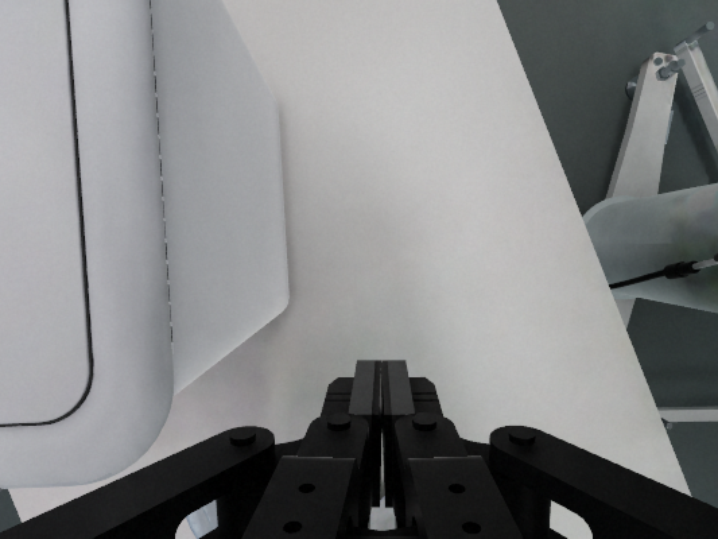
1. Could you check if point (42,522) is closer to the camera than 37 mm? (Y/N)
N
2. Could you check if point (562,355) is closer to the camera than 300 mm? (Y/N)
N
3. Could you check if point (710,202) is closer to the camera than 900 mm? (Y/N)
Y
